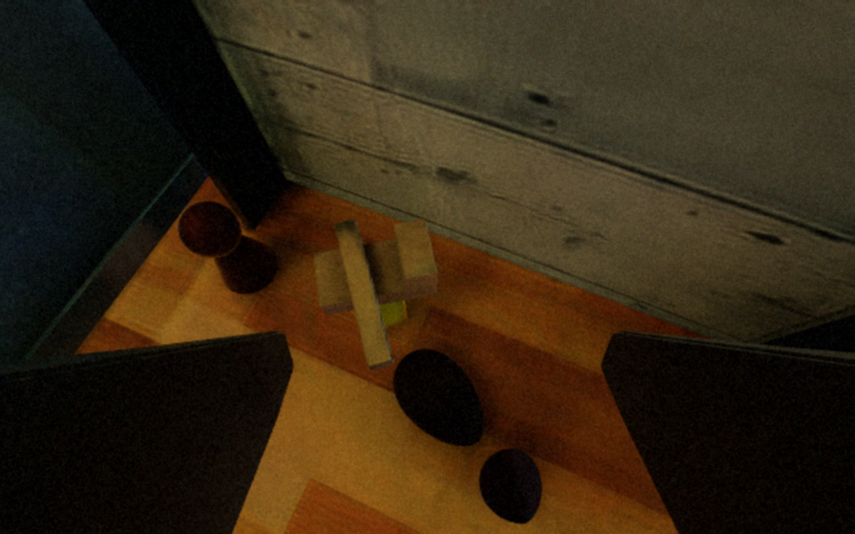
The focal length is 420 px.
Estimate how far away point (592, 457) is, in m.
0.237
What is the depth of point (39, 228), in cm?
28.0
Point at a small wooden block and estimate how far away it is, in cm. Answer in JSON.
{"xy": [412, 262], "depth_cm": 18.7}
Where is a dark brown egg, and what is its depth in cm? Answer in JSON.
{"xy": [416, 378], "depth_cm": 21.7}
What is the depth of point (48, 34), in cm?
25.2
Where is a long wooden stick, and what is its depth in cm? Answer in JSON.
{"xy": [350, 243], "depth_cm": 19.5}
